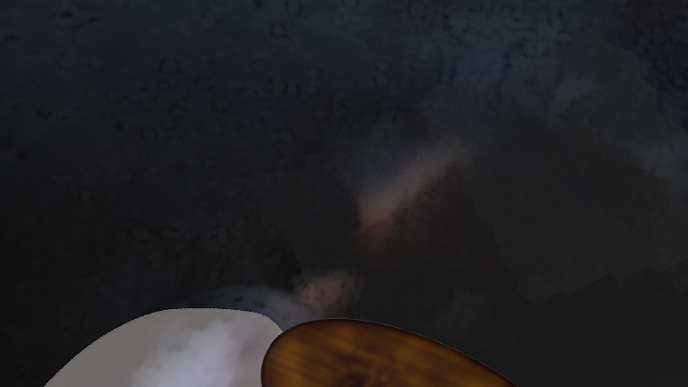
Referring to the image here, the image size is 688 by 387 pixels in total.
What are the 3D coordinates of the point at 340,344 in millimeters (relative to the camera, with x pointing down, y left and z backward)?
(62, 1, -338)

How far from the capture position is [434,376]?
336 mm

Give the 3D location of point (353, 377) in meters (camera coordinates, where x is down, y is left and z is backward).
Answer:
(0.075, -0.004, -0.334)

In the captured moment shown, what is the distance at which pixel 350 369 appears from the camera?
335 mm

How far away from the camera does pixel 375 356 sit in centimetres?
33.7

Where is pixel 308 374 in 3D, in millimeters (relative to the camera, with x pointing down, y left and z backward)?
(74, 14, -334)

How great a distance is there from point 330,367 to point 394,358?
27 mm

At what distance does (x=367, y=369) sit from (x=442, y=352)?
0.032 m

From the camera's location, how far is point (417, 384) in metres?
0.335

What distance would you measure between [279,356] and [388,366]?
4.5cm

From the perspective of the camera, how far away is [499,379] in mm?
337

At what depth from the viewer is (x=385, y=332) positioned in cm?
34.0

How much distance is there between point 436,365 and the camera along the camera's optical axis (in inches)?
13.28

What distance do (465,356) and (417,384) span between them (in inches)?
0.93

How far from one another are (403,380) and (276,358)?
0.053 meters

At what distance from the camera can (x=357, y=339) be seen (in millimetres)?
339

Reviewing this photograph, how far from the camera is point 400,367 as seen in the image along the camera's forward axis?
0.336 m
